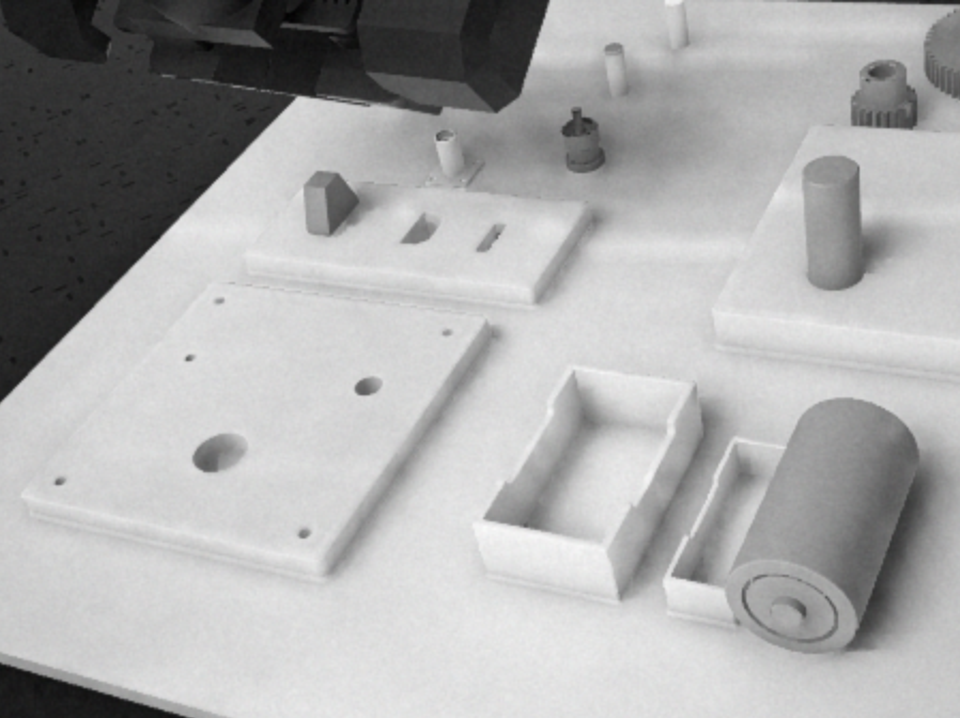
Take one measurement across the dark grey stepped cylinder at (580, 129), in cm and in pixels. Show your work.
Physical size ~ 2.4 cm
Opposite edges: (577, 106), (587, 172)
Size in pixels = sqrt((587 - 577)**2 + (172 - 106)**2) = 67 px
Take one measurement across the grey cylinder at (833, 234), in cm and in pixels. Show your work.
Physical size ~ 3.9 cm
Opposite edges: (829, 156), (836, 290)
Size in pixels = sqrt((836 - 829)**2 + (290 - 156)**2) = 134 px
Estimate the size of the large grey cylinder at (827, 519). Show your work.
Physical size ~ 6.5 cm
Opposite edges: (774, 644), (876, 406)
Size in pixels = sqrt((876 - 774)**2 + (644 - 406)**2) = 259 px
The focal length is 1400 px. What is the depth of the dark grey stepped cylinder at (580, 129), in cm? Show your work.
Distance from the camera = focal length * physical size / size in pixels = 1400 * 2.4 / 67 = 50.1 cm
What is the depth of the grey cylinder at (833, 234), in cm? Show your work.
Distance from the camera = focal length * physical size / size in pixels = 1400 * 3.9 / 134 = 40.7 cm
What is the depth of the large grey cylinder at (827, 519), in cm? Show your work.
Distance from the camera = focal length * physical size / size in pixels = 1400 * 6.5 / 259 = 35.1 cm
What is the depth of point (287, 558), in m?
0.389
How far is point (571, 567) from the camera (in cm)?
36.1
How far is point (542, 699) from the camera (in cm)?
34.7
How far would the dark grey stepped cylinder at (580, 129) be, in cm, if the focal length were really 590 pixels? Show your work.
Distance from the camera = focal length * physical size / size in pixels = 590 * 2.4 / 67 = 21.1 cm
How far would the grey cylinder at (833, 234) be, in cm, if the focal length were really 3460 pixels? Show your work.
Distance from the camera = focal length * physical size / size in pixels = 3460 * 3.9 / 134 = 100.7 cm
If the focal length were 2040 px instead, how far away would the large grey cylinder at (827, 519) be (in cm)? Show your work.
Distance from the camera = focal length * physical size / size in pixels = 2040 * 6.5 / 259 = 51.2 cm
